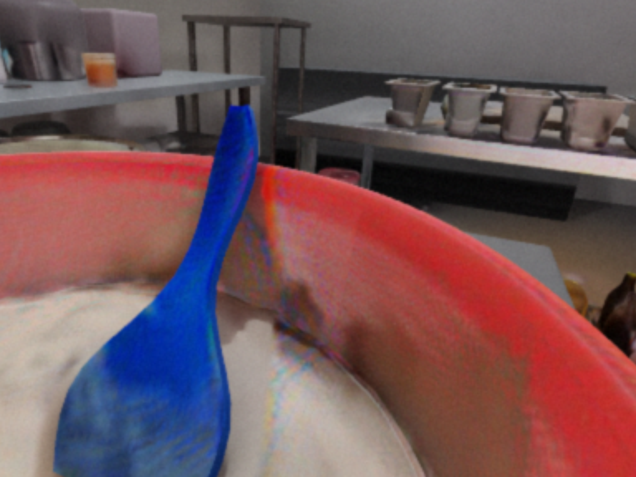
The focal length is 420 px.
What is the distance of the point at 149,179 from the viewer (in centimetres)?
22.3

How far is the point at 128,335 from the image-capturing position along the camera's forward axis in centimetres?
16.8

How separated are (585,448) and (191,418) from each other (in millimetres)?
115

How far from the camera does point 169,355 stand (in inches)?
6.38

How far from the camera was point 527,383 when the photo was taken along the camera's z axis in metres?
0.106

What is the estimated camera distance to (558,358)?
0.100 m

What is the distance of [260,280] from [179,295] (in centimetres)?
5.4

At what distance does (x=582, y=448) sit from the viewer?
86 millimetres

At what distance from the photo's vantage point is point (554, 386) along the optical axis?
0.322 ft

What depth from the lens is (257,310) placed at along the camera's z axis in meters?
0.218

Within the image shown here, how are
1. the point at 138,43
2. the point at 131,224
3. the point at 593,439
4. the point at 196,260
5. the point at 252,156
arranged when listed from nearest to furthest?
the point at 593,439
the point at 196,260
the point at 252,156
the point at 131,224
the point at 138,43

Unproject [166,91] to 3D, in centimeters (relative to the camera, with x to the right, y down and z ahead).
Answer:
(-55.9, -53.6, 147.8)

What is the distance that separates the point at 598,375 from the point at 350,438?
8.9cm

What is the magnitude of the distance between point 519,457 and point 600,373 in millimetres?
30

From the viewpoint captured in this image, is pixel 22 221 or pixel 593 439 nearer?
pixel 593 439

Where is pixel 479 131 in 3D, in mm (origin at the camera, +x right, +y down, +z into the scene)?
(382, -258, 1015)

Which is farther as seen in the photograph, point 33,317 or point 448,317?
point 33,317
